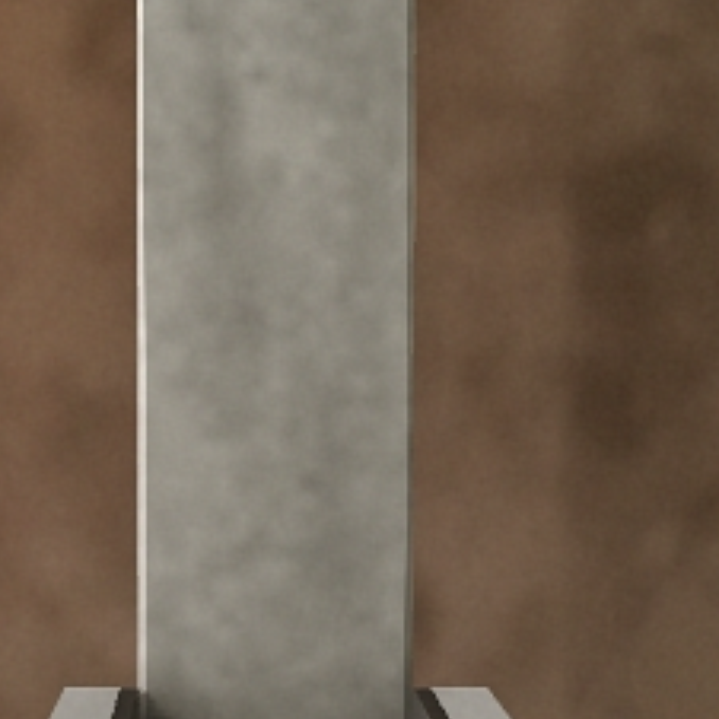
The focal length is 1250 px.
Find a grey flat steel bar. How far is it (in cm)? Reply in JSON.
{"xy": [227, 233], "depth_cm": 11.0}
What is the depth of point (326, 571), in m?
0.11
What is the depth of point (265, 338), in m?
0.11
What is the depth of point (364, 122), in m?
0.11
